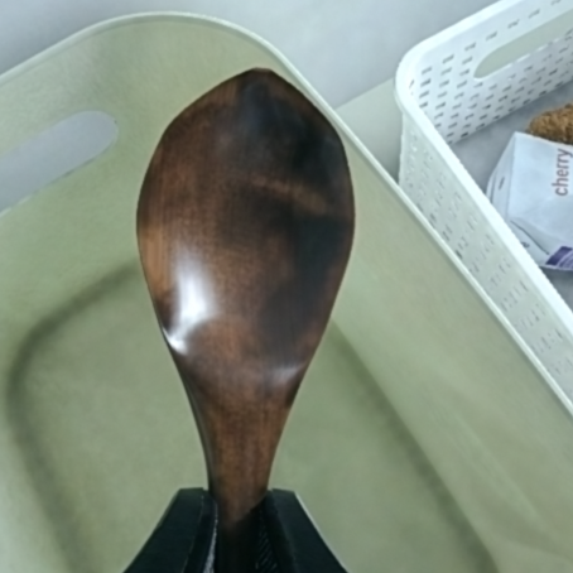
**Compare the dark brown wooden spoon seen at (234, 312) with the spot at (20, 365): which one is closer to the camera?
(A) the spot at (20, 365) (B) the dark brown wooden spoon seen at (234, 312)**
B

**Could you estimate how far the spot at (29, 316) is from the camera?
(A) 93 millimeters (B) 134 millimeters (C) 283 millimeters (D) 195 millimeters**
C

**Roughly how far is the spot at (307, 193) from the dark brown wooden spoon seen at (234, 312) in the actual scene?
(A) 46 millimeters (B) 27 millimeters**
B

**The spot at (158, 400) or the spot at (92, 81), which one's closer?
(A) the spot at (92, 81) (B) the spot at (158, 400)**
A

**The spot at (173, 289) vs the spot at (557, 192): is the first one farther from the camera?
(A) Yes (B) No**
B

**Work out how far the spot at (307, 193) is from the camera's viewpoint.
(A) 119 millimeters (B) 77 millimeters (C) 279 millimeters (D) 182 millimeters**
A

**how far apart the spot at (20, 365) and the spot at (158, 400)
(A) 224 millimeters (B) 70 millimeters (C) 39 millimeters (D) 126 millimeters**
B

